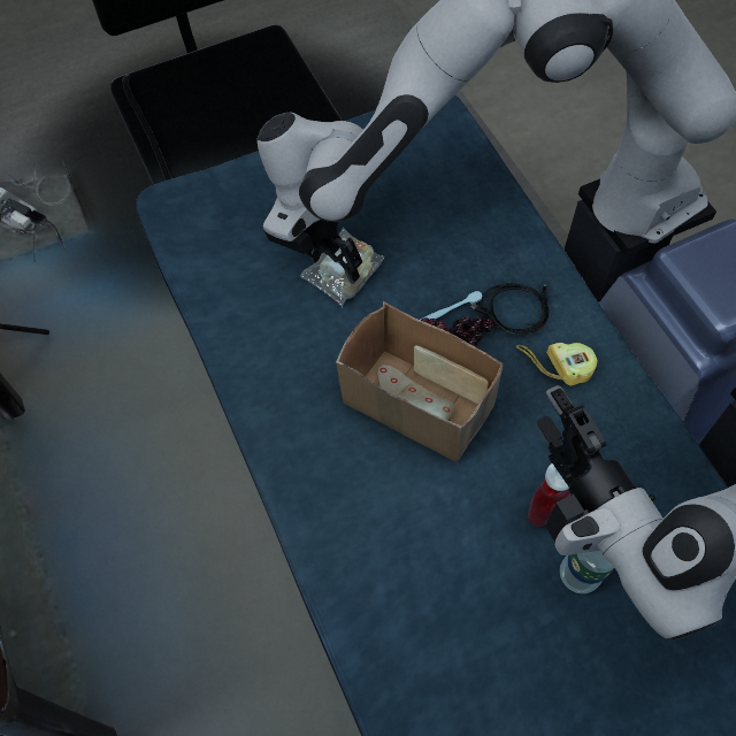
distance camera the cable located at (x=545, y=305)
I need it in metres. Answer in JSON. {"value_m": 1.62}
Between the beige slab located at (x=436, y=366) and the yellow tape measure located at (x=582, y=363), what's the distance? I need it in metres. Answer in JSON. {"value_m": 0.26}
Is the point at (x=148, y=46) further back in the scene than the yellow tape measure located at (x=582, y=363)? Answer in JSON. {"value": true}
